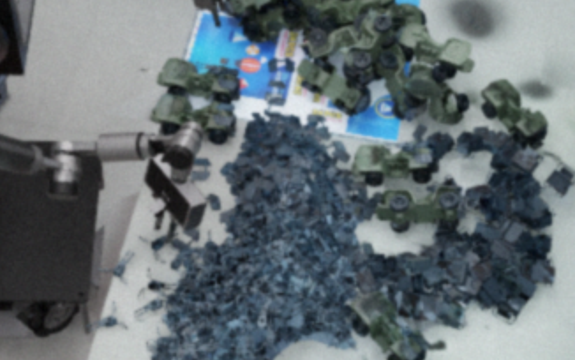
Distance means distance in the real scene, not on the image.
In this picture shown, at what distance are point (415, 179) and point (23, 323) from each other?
49.11 inches

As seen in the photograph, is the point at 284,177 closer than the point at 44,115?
Yes

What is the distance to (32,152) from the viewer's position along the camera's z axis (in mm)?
2650

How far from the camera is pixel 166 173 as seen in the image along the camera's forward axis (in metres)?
2.783

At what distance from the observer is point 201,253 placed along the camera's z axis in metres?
2.900

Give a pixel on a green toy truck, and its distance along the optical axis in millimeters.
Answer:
(249, 4), 3219 millimeters

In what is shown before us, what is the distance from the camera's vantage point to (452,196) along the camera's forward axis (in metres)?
2.908

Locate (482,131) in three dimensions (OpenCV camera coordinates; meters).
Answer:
(0.467, -0.117, 3.108)

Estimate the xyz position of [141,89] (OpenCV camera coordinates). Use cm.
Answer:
(-45.4, -28.4, 410.5)

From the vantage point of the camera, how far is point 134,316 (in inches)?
110.44

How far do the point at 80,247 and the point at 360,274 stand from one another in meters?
0.863

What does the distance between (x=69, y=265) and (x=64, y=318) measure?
0.904 feet

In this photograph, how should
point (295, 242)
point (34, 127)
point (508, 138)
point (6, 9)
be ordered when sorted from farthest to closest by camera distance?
point (34, 127) > point (508, 138) > point (295, 242) > point (6, 9)

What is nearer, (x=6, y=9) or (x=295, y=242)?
(x=6, y=9)

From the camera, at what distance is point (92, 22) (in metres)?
4.262

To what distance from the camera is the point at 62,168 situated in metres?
2.716

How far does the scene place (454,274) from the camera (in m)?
2.844

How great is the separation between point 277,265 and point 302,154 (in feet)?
1.160
